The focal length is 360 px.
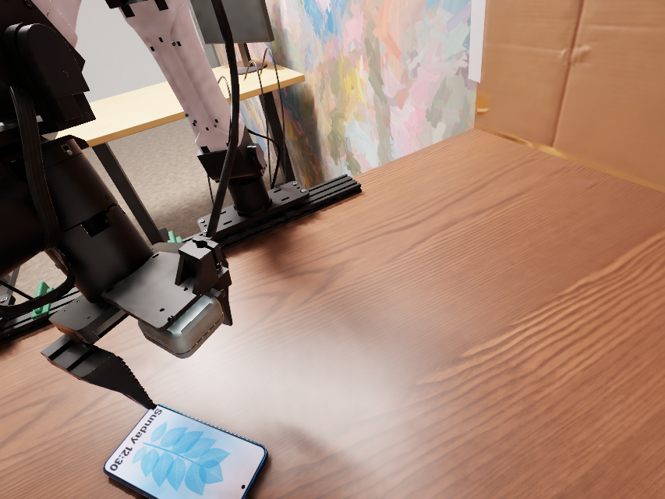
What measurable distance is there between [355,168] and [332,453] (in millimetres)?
1372

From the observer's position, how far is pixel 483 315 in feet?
1.442

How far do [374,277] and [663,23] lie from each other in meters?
0.514

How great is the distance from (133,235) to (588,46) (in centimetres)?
70.0

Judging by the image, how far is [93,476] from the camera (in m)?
0.373

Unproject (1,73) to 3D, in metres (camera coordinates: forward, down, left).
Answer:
(0.195, -0.093, 0.174)

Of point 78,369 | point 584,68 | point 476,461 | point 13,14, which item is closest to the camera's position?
point 13,14

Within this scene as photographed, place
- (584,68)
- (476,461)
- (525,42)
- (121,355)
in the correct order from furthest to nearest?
(525,42), (584,68), (121,355), (476,461)

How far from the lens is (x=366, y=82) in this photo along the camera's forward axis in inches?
48.28

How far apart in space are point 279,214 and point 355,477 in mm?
454

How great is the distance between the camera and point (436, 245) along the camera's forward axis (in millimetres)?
555

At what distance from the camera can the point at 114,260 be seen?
26.0 centimetres

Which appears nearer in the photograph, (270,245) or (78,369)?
(78,369)

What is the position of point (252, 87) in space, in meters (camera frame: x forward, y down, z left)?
(1.586, -0.703, 0.344)

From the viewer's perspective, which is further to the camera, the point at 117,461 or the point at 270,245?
the point at 270,245

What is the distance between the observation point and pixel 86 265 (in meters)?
0.253

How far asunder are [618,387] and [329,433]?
285 millimetres

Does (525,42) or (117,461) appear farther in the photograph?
(525,42)

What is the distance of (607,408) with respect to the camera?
334mm

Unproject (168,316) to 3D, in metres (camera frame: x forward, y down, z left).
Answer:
(0.229, 0.041, 0.102)

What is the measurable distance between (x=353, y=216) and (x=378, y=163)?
0.794 m

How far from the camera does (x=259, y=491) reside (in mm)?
334

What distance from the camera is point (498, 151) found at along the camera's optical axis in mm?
748
